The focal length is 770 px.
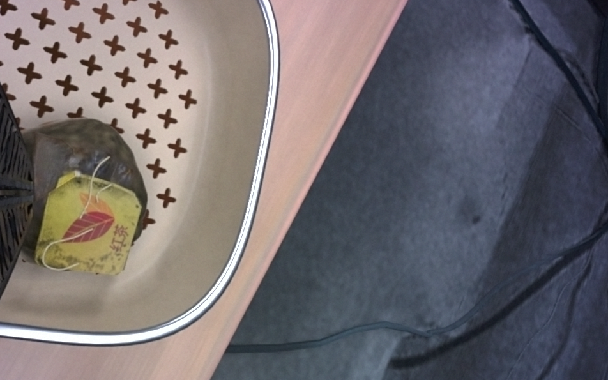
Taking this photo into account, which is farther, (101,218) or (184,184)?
(184,184)

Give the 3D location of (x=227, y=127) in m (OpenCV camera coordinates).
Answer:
(-0.028, -0.023, 0.286)

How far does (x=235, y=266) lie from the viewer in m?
0.264

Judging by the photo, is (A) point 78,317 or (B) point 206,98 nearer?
(A) point 78,317

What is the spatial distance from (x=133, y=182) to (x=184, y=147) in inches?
1.73

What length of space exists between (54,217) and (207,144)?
7.6 cm

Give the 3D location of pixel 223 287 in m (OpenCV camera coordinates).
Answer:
(-0.027, 0.033, 0.261)

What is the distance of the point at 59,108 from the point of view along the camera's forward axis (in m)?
0.257

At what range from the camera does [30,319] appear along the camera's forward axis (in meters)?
0.233

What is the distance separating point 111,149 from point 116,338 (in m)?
0.058

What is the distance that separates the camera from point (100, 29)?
10.47 inches

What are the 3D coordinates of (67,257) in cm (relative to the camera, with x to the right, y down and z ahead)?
(-7.0, 2.0, 22.9)

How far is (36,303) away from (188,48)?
0.105m

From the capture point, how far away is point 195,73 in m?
0.288

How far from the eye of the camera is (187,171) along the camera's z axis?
0.936ft

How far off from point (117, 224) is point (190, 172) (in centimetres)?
5.2

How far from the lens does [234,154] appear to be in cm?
28.0

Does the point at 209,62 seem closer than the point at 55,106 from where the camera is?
No

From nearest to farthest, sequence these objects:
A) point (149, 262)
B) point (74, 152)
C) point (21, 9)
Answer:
1. point (74, 152)
2. point (21, 9)
3. point (149, 262)

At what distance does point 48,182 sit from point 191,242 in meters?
0.067

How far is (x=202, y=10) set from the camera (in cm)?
28.4

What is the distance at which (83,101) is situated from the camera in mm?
262

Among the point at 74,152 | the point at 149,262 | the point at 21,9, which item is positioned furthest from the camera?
the point at 149,262
